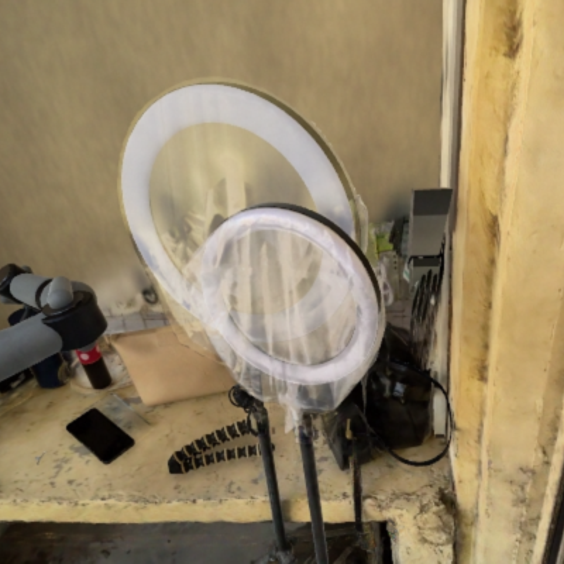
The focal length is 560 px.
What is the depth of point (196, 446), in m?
1.194
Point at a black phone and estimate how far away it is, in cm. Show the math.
Location: (85, 429)
Endpoints: (87, 449), (112, 422)
Span in pixels = sqrt((112 - 87)^2 + (449 - 422)^2) = 37 px
True span ≈ 8.0 cm
Depth = focal length * true span / span in pixels = 560 * 8.0 / 37 = 121.1 cm
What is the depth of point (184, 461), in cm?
120.6
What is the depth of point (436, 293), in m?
1.118
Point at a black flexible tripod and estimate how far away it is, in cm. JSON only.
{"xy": [179, 463], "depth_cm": 119.3}
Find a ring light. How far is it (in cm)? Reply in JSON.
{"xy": [299, 326], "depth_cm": 75.7}
